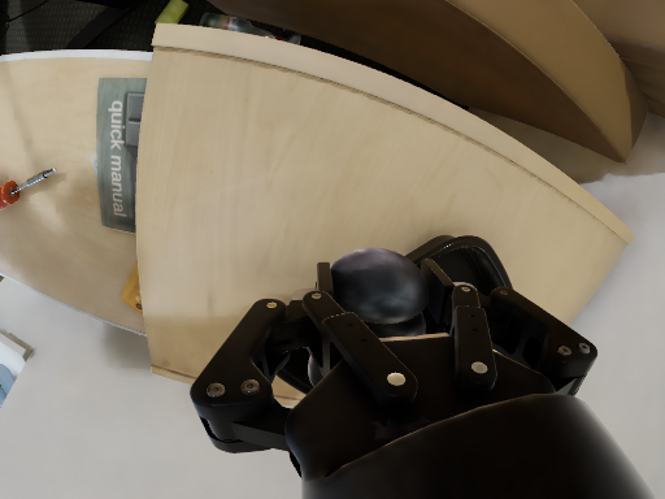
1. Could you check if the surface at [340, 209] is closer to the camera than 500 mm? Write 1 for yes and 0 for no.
1
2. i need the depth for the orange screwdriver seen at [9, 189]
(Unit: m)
~0.199 m
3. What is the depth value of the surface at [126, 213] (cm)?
~24.8 cm
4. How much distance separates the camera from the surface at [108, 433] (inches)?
~11.2 in
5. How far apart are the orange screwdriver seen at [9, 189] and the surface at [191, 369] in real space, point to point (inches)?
~13.0 in
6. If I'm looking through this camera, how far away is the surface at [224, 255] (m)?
~0.240 m
